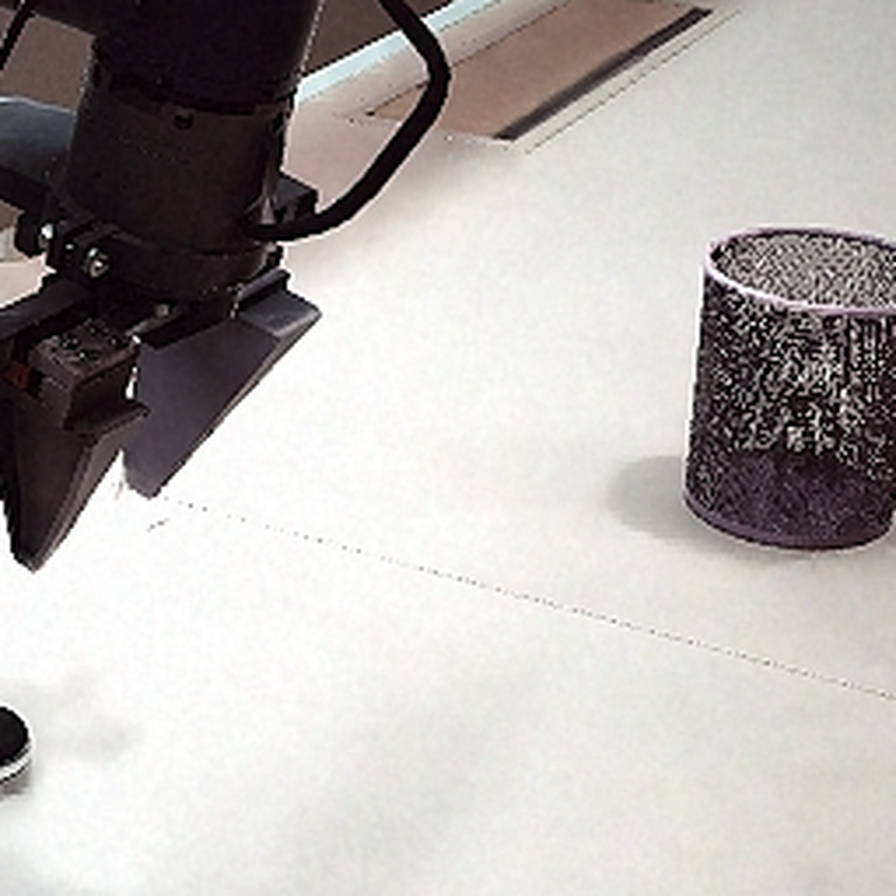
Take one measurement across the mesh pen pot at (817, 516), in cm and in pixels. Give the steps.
Real span ≈ 13.0 cm
Edge pixels: (798, 548), (830, 227)
Span in pixels = sqrt((830 - 798)^2 + (548 - 227)^2) = 323 px
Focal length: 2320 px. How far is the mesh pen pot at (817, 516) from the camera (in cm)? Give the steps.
Depth = focal length * real span / span in pixels = 2320 * 13.0 / 323 = 93.4 cm
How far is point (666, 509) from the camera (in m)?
0.909
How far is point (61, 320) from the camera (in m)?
0.634
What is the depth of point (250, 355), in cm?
69.0
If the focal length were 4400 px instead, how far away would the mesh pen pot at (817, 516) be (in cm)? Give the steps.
Depth = focal length * real span / span in pixels = 4400 * 13.0 / 323 = 177.1 cm
